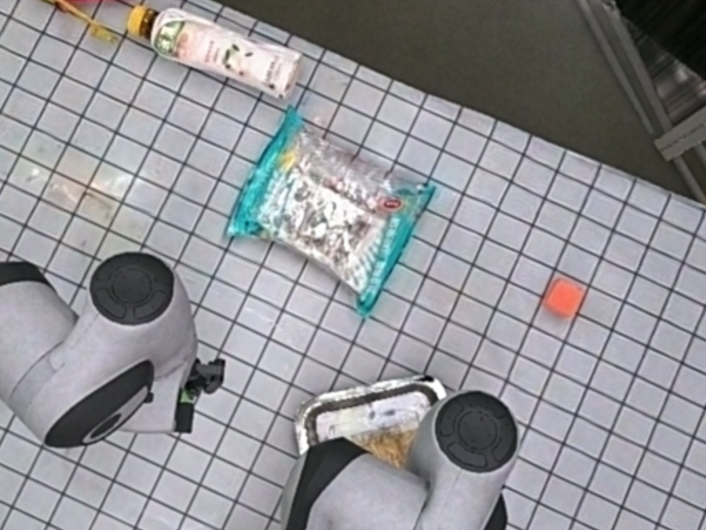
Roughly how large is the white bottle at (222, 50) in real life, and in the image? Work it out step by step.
Actual size ≈ 20.5 cm
Edges: (140, 21), (297, 77)
Apparent size = √((297 − 140)² + (77 − 21)²) = 167 px
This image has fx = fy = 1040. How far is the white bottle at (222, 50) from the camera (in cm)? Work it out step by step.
Depth = focal length × actual size ÷ apparent size = 1040 × 20.5 ÷ 167 = 127.7 cm
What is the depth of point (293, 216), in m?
1.267
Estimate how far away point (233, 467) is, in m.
1.255
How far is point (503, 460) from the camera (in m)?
0.839
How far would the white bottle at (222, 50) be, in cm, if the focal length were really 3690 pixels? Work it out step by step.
Depth = focal length × actual size ÷ apparent size = 3690 × 20.5 ÷ 167 = 453.0 cm
